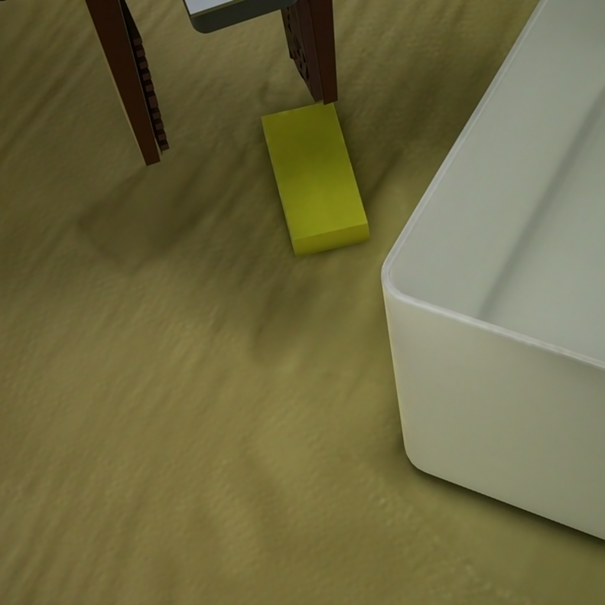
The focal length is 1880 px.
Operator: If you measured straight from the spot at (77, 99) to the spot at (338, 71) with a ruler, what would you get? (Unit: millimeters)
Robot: 75 millimetres.
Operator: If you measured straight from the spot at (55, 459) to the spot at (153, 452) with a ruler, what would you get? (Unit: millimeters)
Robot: 25 millimetres.
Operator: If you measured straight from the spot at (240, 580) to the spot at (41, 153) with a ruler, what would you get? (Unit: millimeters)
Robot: 150 millimetres.
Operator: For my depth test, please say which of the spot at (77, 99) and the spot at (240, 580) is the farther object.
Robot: The spot at (77, 99).
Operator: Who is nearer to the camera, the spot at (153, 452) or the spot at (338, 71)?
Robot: The spot at (153, 452).
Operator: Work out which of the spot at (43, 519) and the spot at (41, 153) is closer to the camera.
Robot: The spot at (43, 519).
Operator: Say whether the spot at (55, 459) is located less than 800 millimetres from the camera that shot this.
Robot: Yep.
